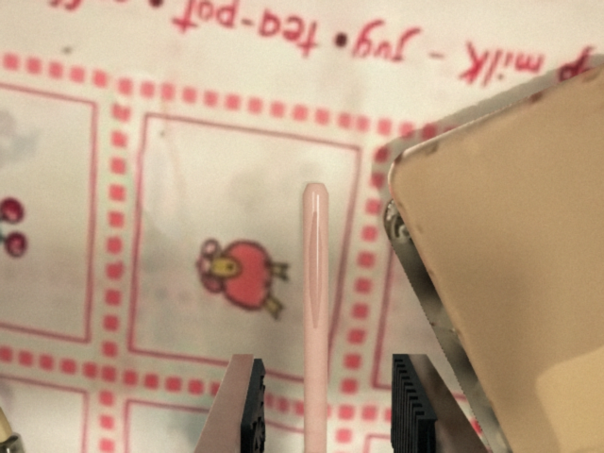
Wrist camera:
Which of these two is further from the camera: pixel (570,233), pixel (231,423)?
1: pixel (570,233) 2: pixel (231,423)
1: pixel (570,233)
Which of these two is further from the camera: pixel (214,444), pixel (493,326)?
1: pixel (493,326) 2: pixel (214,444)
1: pixel (493,326)
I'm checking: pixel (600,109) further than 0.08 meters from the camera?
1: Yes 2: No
1: Yes
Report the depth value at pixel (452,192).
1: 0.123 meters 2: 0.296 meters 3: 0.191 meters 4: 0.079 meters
3: 0.191 meters
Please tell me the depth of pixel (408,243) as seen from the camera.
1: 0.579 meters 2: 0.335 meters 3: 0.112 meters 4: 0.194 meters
4: 0.194 meters
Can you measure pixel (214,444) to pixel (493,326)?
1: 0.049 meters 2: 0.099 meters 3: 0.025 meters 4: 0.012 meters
2: 0.099 meters
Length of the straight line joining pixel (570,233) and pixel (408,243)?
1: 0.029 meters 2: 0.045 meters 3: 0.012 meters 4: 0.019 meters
2: 0.045 meters
